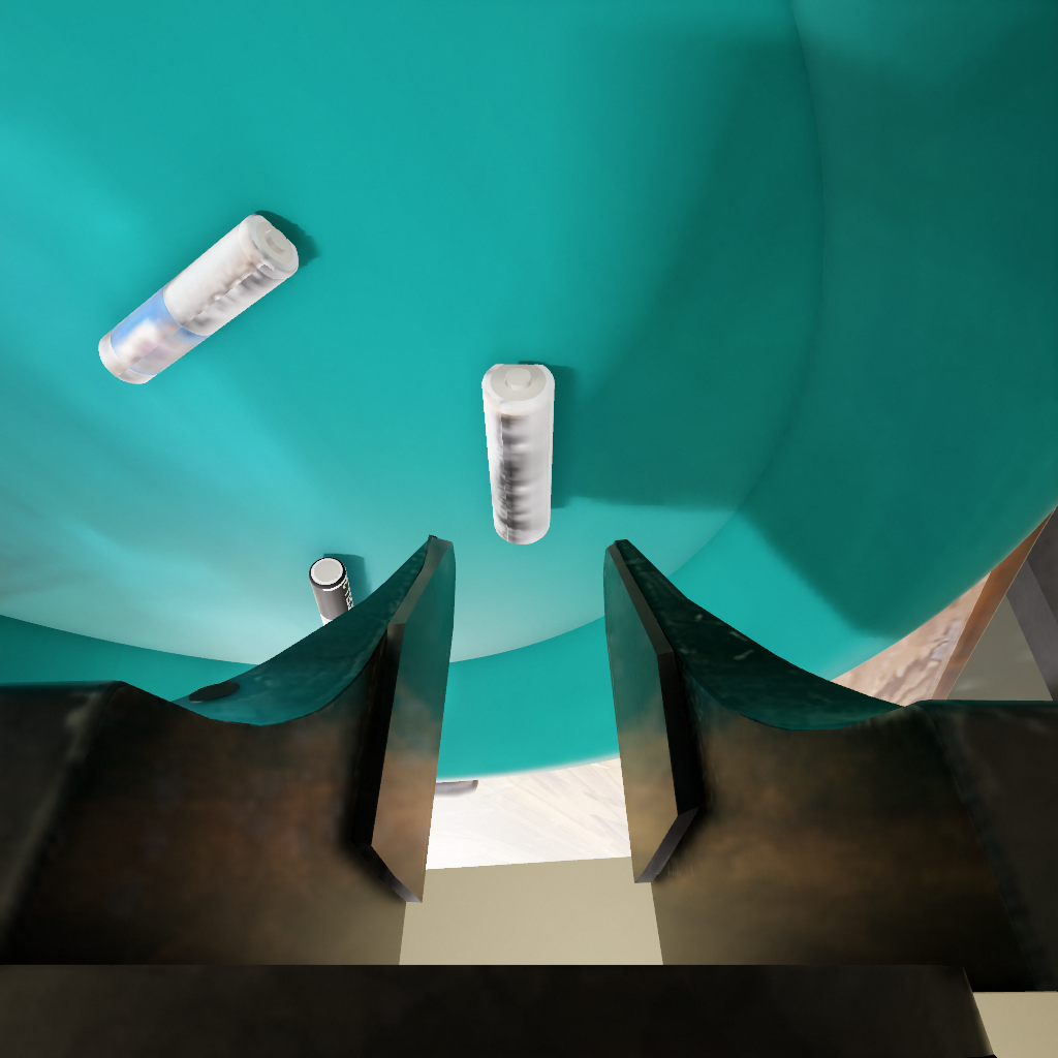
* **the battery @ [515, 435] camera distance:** 13.6 cm
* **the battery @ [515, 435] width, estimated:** 1.4 cm
